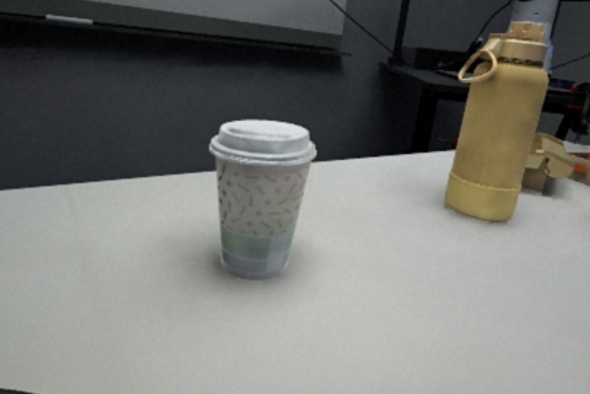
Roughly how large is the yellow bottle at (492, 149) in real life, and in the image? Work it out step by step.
Actual size ≈ 21.1 cm
Edge pixels: (475, 218), (515, 58)
Size in the image = √((515 - 475)² + (218 - 58)²) = 165 px
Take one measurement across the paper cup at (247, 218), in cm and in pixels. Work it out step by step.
Actual size ≈ 6.7 cm
Edge pixels: (219, 217), (297, 222)
Size in the image = √((297 - 219)² + (222 - 217)²) = 78 px
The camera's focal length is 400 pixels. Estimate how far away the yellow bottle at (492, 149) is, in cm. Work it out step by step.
Distance from the camera = focal length × actual size / size in the image = 400 × 21.1 / 165 = 51.2 cm
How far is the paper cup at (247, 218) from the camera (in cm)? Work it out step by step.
Distance from the camera = focal length × actual size / size in the image = 400 × 6.7 / 78 = 34.4 cm
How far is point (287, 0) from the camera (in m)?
1.617
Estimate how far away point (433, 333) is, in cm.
31.1
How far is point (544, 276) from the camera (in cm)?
41.4
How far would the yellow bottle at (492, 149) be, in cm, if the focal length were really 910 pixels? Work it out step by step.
Distance from the camera = focal length × actual size / size in the image = 910 × 21.1 / 165 = 116.4 cm
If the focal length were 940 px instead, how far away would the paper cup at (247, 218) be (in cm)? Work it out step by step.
Distance from the camera = focal length × actual size / size in the image = 940 × 6.7 / 78 = 80.7 cm
